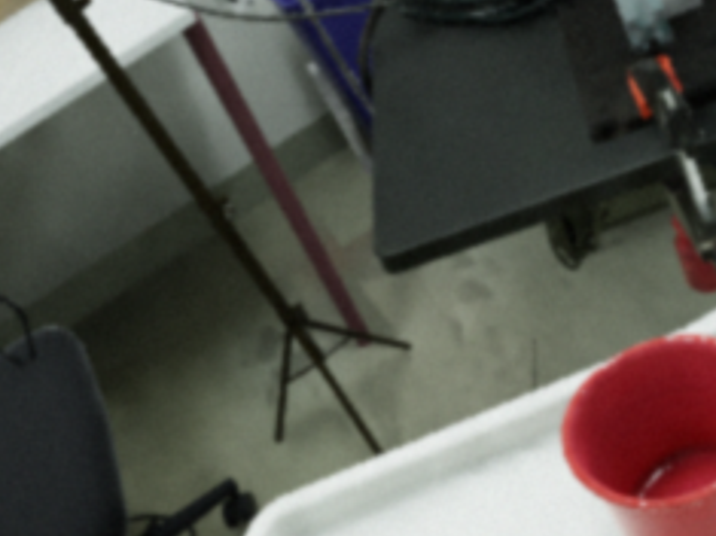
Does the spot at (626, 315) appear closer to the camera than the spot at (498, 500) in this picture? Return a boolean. false
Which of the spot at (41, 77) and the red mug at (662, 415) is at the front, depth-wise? the red mug at (662, 415)
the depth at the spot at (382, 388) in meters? 1.71 metres
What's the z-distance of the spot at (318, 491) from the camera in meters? 0.52 metres
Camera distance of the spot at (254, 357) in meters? 1.96 metres
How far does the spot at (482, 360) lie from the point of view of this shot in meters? 1.64 metres
